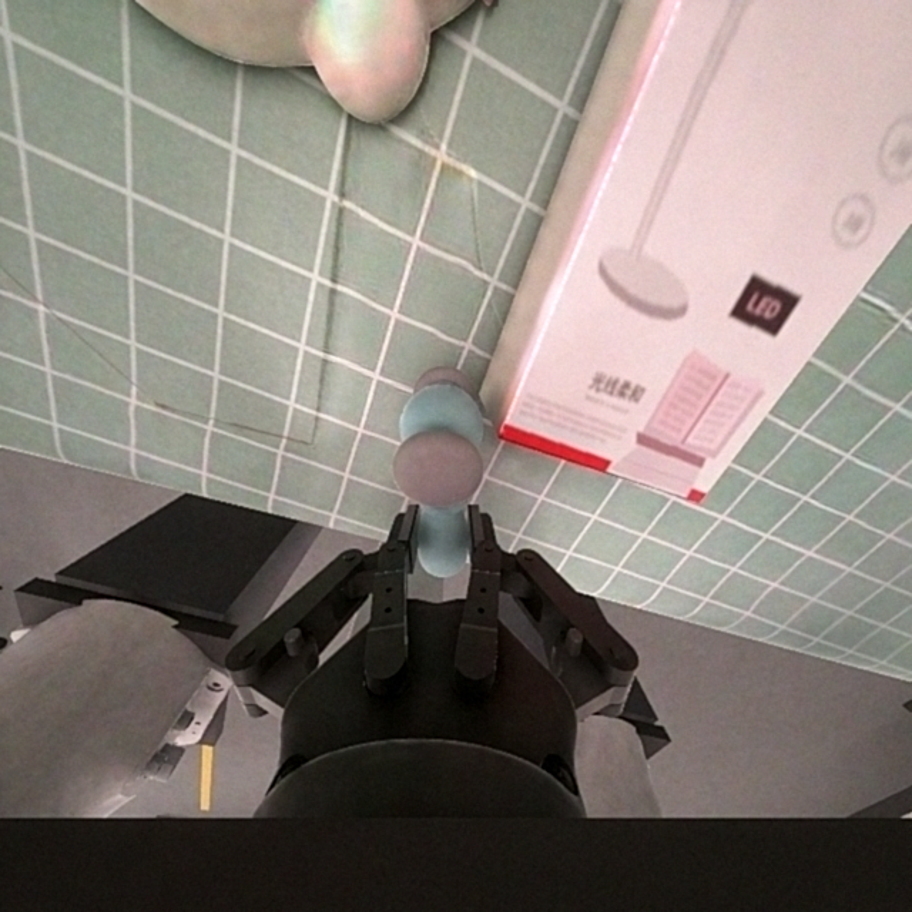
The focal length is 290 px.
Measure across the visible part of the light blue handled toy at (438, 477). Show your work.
Real size ≈ 12.0 cm
Edge pixels: (438, 366), (438, 577)
Size in the image = 577 - 366 = 211 px
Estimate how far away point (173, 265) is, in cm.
16.4
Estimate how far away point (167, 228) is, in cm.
15.7
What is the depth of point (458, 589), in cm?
119.0
